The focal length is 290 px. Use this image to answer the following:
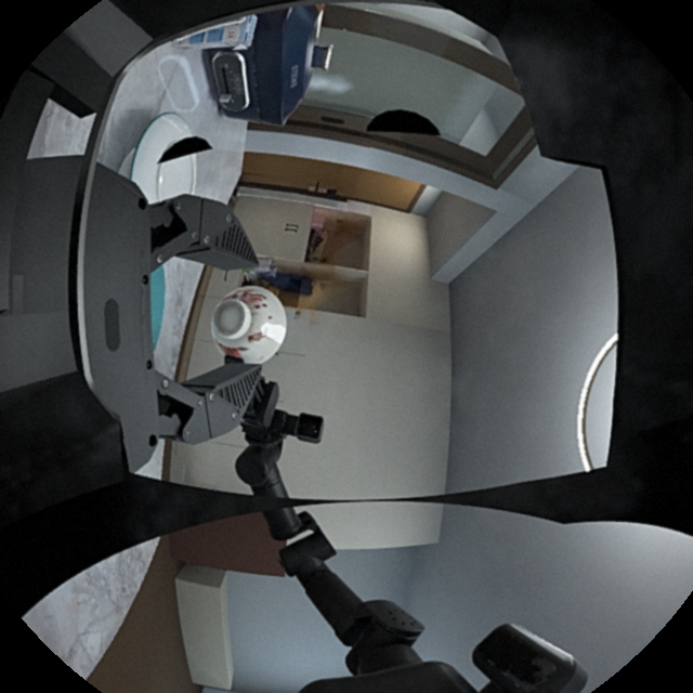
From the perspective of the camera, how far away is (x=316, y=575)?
484mm

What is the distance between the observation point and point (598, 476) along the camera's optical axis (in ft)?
0.038

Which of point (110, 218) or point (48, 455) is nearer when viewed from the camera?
point (48, 455)

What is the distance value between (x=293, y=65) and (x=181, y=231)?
1.661 feet

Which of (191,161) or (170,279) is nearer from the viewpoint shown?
(191,161)

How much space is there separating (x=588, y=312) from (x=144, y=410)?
1.936m

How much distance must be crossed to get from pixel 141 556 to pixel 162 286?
50.4 cm

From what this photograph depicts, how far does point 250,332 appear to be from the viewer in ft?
1.134

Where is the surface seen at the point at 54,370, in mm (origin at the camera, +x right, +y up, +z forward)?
(-25, -2, 16)

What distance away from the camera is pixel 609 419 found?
1.065 m

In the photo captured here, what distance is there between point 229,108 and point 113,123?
32.0cm

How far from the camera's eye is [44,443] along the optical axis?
12 millimetres

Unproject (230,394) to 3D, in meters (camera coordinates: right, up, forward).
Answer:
(-0.064, -0.027, 0.152)

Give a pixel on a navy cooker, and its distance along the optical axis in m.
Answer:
(299,49), 0.308 m

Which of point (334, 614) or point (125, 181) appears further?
point (334, 614)

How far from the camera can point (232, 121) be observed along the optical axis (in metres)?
0.549

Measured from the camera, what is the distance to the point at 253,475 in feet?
1.756

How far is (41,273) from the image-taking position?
1.32 inches
